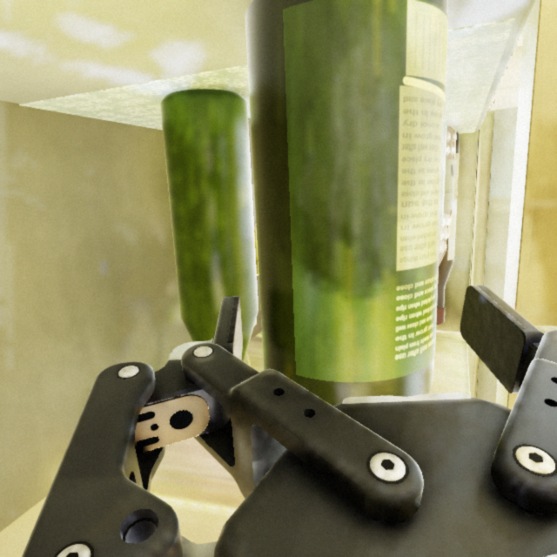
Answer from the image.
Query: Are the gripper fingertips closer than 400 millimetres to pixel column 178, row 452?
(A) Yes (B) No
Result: (A) Yes
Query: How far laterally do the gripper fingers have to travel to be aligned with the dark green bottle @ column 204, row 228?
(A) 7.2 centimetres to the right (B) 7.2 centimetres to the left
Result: (B) 7.2 centimetres to the left
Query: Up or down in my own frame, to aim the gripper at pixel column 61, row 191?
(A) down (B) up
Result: (B) up
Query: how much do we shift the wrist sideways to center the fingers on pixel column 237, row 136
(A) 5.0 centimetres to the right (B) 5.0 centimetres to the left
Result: (B) 5.0 centimetres to the left
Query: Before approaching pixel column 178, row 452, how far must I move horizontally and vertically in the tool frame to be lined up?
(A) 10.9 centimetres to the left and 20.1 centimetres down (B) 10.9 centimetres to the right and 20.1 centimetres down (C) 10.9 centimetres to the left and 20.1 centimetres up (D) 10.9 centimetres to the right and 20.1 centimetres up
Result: (A) 10.9 centimetres to the left and 20.1 centimetres down
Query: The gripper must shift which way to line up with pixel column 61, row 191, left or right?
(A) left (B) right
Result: (A) left
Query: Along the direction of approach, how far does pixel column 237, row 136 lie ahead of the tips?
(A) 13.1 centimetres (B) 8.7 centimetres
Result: (A) 13.1 centimetres
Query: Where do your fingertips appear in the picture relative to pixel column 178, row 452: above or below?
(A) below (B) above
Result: (B) above
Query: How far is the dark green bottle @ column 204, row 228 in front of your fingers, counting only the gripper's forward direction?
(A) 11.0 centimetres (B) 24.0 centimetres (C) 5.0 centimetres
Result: (A) 11.0 centimetres
